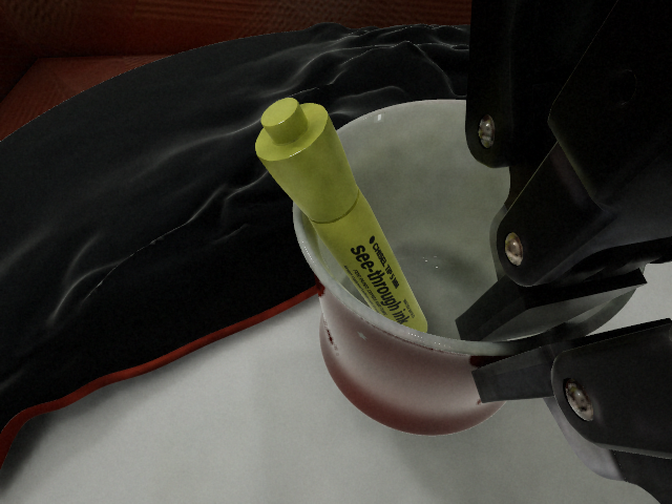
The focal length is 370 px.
depth of the point at (129, 128) relative to the point at (626, 316), how much more
A) 11.7 cm B) 6.5 cm C) 37.3 cm D) 20.9 cm
A
For my depth test, please say which of the point at (271, 26) and the yellow marker seen at (384, 291) is the farther object.
A) the point at (271, 26) B) the yellow marker seen at (384, 291)
A
Under 76 cm from the camera, the point at (240, 76)?
A) No B) Yes
B
Estimate depth: the point at (65, 333).
A) 14.0 cm B) 20.9 cm C) 6.4 cm D) 9.5 cm
B
For this image, determine the depth of the point at (530, 395).
A) 1.9 cm B) 6.4 cm C) 3.5 cm
B
From where this photo was taken, how far away is the point at (452, 170)?
A) 25.8 cm B) 45.0 cm C) 14.8 cm
C
How distant is the point at (240, 76) from the yellow marker seen at (384, 291)?
A) 34.1 cm B) 58.1 cm
A
If you stretched a string from the point at (626, 316) straight to the point at (271, 26), how long would it be?
A) 139.3 cm B) 93.2 cm
B
